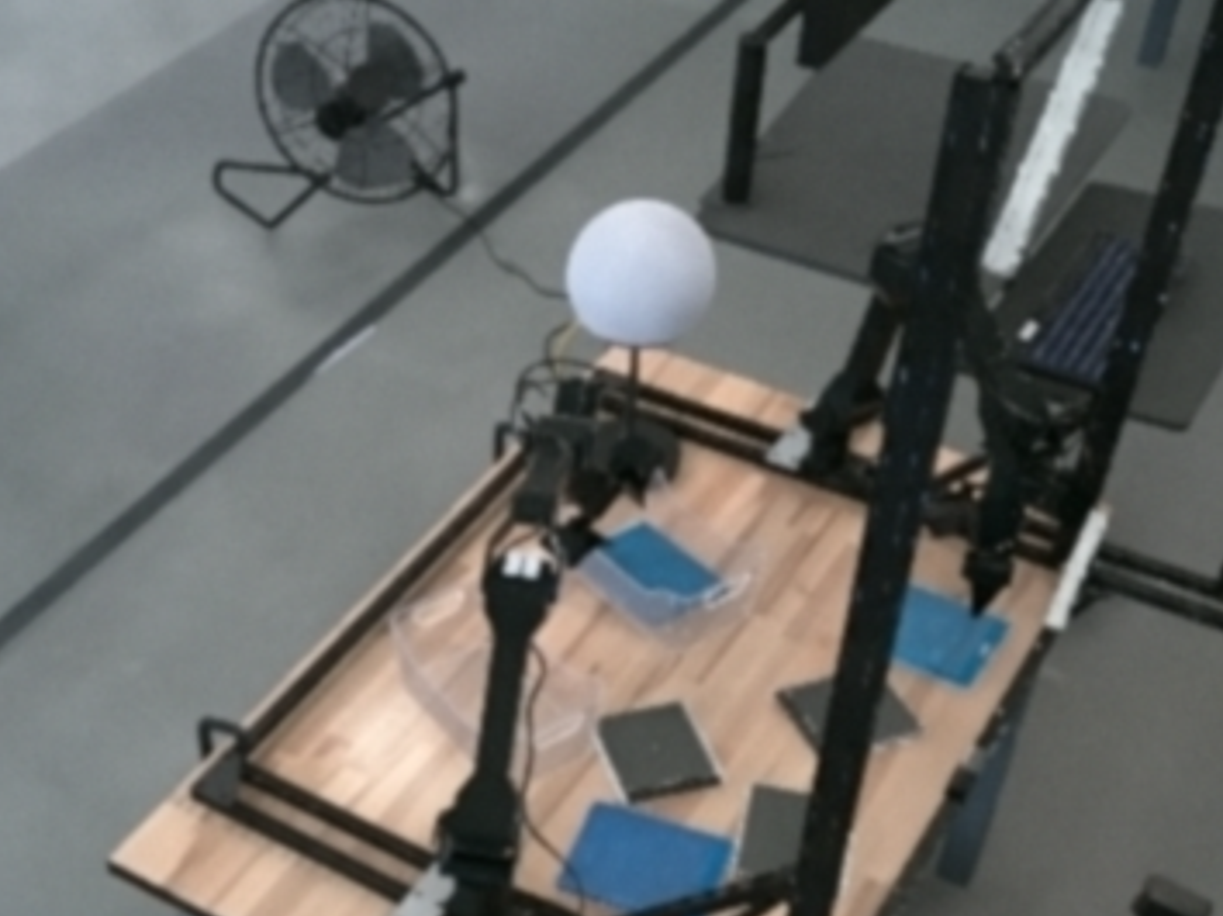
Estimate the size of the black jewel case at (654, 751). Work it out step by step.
True size ≈ 12.6 cm
Opposite edges: (605, 763), (703, 741)
Size in pixels = sqrt((703 - 605)^2 + (763 - 741)^2) = 100 px
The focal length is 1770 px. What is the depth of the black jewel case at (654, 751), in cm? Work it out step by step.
Depth = focal length * true size / size in pixels = 1770 * 12.6 / 100 = 223.0 cm
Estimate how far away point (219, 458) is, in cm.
380.0
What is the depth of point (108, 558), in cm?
357.6
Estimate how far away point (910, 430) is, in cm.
128.0
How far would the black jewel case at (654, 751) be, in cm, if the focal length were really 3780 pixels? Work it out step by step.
Depth = focal length * true size / size in pixels = 3780 * 12.6 / 100 = 476.3 cm
